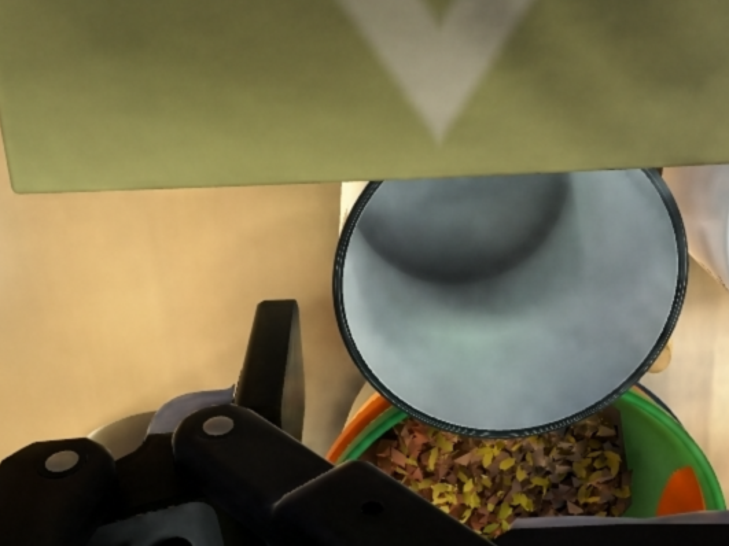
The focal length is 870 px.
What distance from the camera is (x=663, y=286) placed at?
7.34 inches

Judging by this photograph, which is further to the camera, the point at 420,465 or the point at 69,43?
the point at 420,465

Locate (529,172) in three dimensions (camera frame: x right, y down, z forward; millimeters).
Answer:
(21, -13, 111)

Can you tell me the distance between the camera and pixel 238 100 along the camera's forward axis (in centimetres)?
10.6

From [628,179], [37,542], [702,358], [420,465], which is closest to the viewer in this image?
[37,542]

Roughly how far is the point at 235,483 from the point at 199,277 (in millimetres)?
184

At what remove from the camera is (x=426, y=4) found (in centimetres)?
10.3

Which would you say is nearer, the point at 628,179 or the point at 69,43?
the point at 69,43

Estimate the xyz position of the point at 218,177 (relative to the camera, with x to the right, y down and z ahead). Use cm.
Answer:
(-1.8, -1.2, 10.9)

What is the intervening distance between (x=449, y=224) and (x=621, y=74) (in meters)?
0.164

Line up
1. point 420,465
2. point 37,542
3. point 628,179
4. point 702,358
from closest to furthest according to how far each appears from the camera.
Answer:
point 37,542
point 628,179
point 420,465
point 702,358

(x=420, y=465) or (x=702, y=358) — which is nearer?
(x=420, y=465)

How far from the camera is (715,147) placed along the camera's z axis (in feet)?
0.362

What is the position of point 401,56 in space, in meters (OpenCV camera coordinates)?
(0.004, -0.026, 0.105)

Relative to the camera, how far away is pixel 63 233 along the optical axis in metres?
0.272

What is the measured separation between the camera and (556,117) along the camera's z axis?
0.108m

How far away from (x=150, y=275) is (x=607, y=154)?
0.196 metres

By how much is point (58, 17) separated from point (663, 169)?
0.679 feet

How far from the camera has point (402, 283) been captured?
0.863 feet

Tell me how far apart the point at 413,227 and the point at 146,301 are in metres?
0.090

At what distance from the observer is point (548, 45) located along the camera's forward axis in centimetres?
10.5

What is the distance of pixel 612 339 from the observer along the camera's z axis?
202 millimetres

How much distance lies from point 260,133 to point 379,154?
1.5cm
